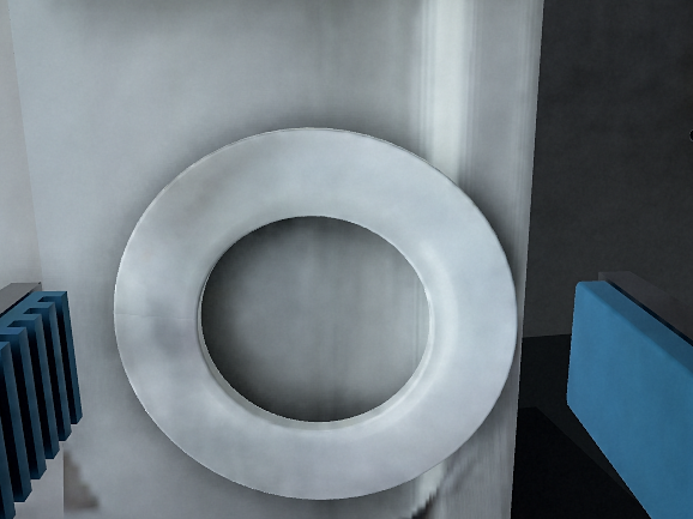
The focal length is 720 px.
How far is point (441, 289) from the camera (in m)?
0.090
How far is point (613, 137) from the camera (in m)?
0.589
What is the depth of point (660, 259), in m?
0.627
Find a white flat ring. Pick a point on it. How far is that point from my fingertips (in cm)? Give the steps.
Where the fingertips would meet: pixel (319, 346), depth ≈ 8.6 cm
White flat ring: pixel (200, 404), depth ≈ 9.6 cm
Forward = object depth - fingertip depth = 9.6 - 8.6 = 1.0 cm
Right of the fingertips ≈ -1.6 cm
Down from the fingertips ≈ 0.9 cm
Straight-line distance = sqrt(forward^2 + right^2 + down^2) = sqrt(1.0^2 + (-1.6)^2 + 0.9^2) = 2.1 cm
